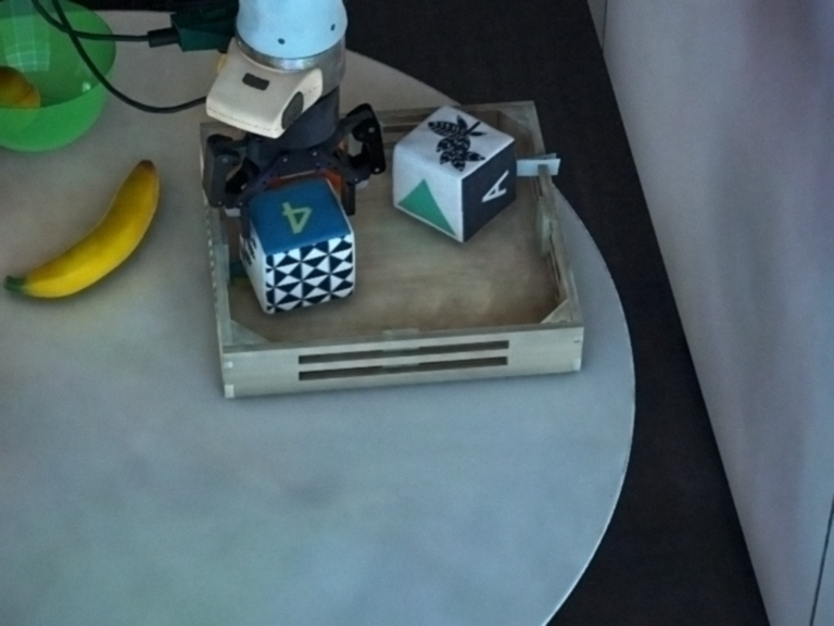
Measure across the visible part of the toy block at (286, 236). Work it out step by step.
Actual size ~ 10.3 cm
Edges: (275, 188), (304, 306)
Size in the image = sqrt((304 - 275)**2 + (306 - 188)**2) = 122 px
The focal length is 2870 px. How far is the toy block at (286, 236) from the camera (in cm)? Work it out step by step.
Depth = focal length * actual size / size in the image = 2870 * 10.3 / 122 = 242.3 cm
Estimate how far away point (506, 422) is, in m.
2.38
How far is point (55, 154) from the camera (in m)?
2.59
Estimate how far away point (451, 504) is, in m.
2.31
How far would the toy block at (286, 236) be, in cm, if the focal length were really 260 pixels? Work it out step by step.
Depth = focal length * actual size / size in the image = 260 * 10.3 / 122 = 22.0 cm
